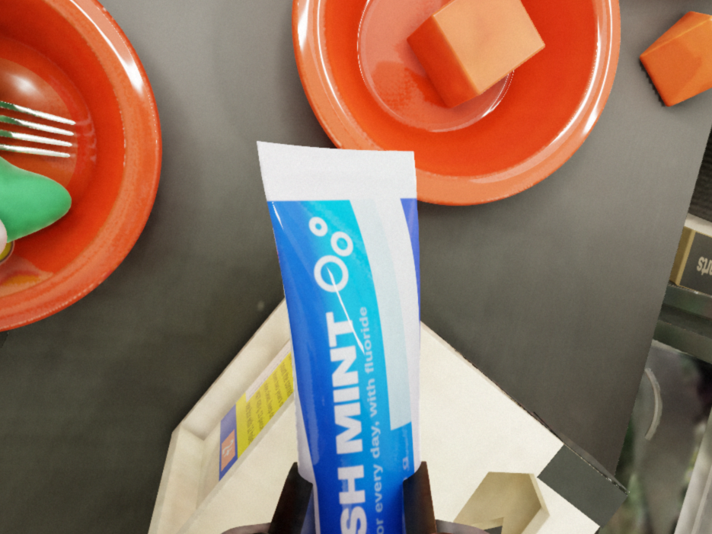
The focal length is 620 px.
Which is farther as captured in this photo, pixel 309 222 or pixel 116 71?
pixel 116 71

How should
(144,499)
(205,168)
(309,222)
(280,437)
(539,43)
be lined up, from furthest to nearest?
1. (144,499)
2. (205,168)
3. (539,43)
4. (280,437)
5. (309,222)

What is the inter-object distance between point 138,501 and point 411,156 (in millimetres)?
294

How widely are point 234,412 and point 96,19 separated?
20.6cm

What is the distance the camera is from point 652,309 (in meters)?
0.418

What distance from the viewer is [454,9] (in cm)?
31.0

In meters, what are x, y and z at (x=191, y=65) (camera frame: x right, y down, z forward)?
(-0.088, -0.108, 0.335)

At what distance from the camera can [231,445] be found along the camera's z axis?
12.15 inches

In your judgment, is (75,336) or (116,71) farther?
(75,336)

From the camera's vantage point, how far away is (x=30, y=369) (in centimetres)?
34.4

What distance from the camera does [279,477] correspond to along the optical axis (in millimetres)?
233

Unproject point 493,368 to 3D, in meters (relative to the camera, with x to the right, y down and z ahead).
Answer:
(0.089, 0.065, 0.400)

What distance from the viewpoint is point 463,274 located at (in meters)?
0.386

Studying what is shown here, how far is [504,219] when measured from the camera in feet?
1.264

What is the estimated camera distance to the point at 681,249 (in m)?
0.502

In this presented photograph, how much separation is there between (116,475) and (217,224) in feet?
0.504

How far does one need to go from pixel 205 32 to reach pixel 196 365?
184 mm
